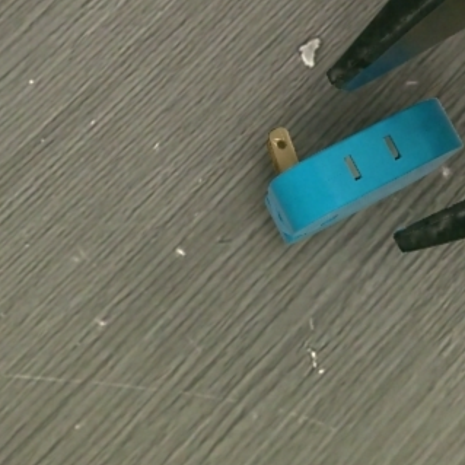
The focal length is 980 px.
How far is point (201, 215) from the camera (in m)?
0.333
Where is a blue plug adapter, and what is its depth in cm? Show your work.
Location: (385, 150)
Endpoints: (268, 193), (442, 106)
Span in the image = √((442 − 268)² + (193 − 106)²) = 195 px
Real span ≈ 5.6 cm
Depth = focal length × real span ÷ span in the image = 980 × 5.6 ÷ 195 = 28.1 cm
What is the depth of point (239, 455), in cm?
31.6
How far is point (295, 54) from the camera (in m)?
0.348
